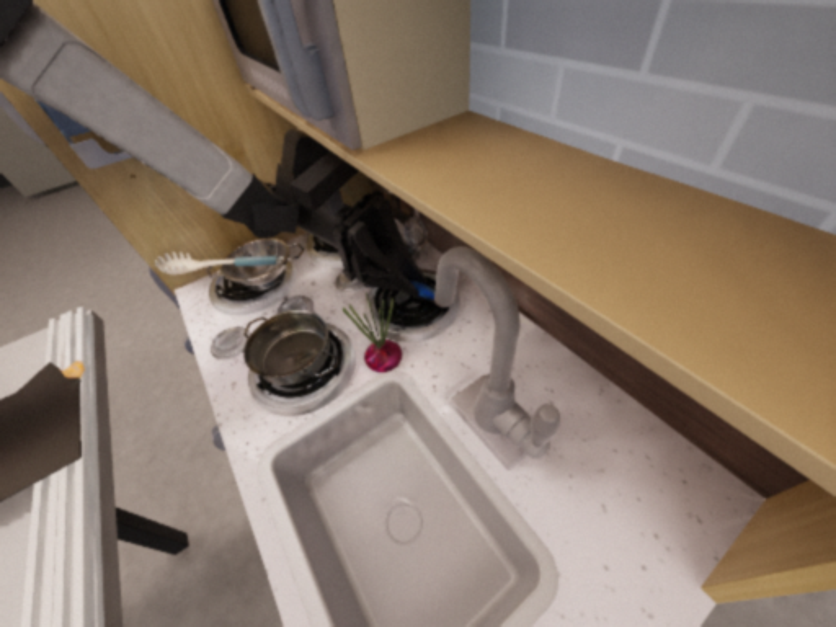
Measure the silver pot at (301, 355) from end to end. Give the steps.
Physical size ≈ 9.9 cm
Endpoints: (245, 360), (327, 335)
Size in the image = √((327 − 245)² + (360 − 335)²) = 86 px
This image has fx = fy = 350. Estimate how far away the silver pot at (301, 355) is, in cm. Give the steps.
Depth = focal length × physical size / size in the image = 350 × 9.9 / 86 = 40.3 cm
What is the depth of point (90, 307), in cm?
150.9
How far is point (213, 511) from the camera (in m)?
0.914
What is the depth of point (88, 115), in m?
0.288
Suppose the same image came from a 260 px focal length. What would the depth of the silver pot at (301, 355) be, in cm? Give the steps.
Depth = focal length × physical size / size in the image = 260 × 9.9 / 86 = 29.9 cm
